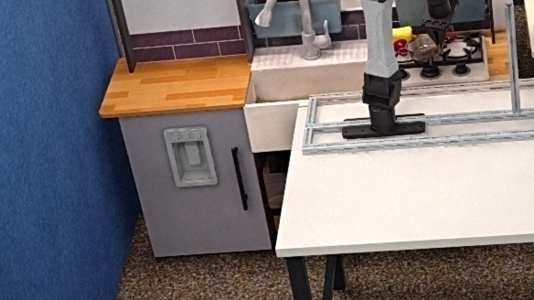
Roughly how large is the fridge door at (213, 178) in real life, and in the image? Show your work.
Real size ≈ 34.1 cm
Opposite edges: (138, 194), (256, 170)
Size in pixels = √((256 - 138)² + (194 - 170)²) = 120 px
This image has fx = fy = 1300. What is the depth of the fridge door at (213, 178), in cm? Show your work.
Distance from the camera = focal length × real size / size in pixels = 1300 × 34.1 / 120 = 369.4 cm
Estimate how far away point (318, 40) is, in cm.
350.7
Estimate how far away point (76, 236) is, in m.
3.273
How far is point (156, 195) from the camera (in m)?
3.570
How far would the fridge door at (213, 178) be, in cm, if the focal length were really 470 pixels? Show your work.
Distance from the camera = focal length × real size / size in pixels = 470 × 34.1 / 120 = 133.6 cm
